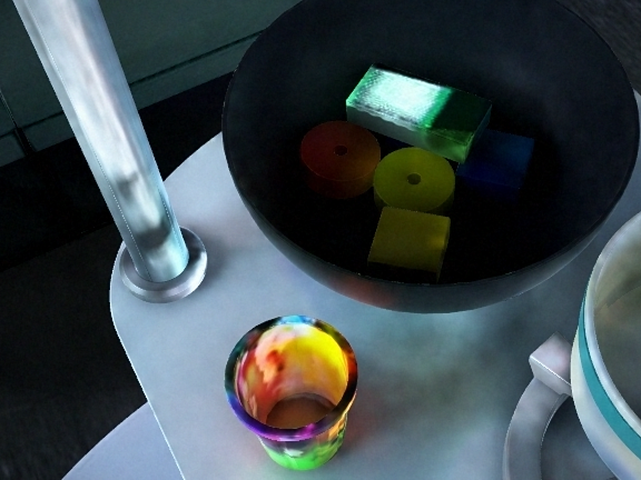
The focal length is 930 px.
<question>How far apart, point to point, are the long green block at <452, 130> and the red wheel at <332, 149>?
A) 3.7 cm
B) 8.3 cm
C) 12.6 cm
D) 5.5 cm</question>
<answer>D</answer>
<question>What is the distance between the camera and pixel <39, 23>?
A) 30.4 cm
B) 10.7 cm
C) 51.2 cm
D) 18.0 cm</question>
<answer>A</answer>
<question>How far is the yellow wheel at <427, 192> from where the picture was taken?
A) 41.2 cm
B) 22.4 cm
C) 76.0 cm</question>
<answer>A</answer>
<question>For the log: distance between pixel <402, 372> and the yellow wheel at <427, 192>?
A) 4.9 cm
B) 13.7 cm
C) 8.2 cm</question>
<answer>C</answer>
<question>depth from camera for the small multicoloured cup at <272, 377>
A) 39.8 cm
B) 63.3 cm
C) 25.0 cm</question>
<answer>A</answer>
